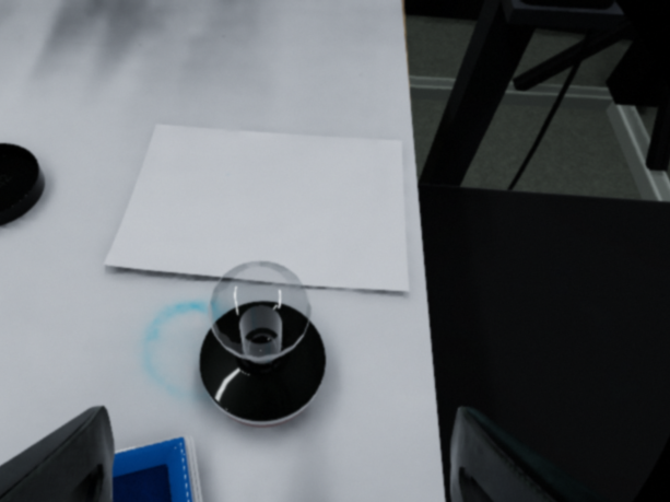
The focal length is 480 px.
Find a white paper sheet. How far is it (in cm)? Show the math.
Location: (295, 199)
Endpoints: (131, 198), (404, 216)
Size in pixels = √((404 − 131)² + (216 − 198)²) = 274 px
Actual size ≈ 14.7 cm
Distance from the camera = focal length × actual size / size in pixels = 480 × 14.7 / 274 = 25.8 cm
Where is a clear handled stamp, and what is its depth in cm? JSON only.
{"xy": [254, 313], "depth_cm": 14.7}
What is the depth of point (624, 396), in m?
0.39
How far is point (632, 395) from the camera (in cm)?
39.1
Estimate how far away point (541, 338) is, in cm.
41.7
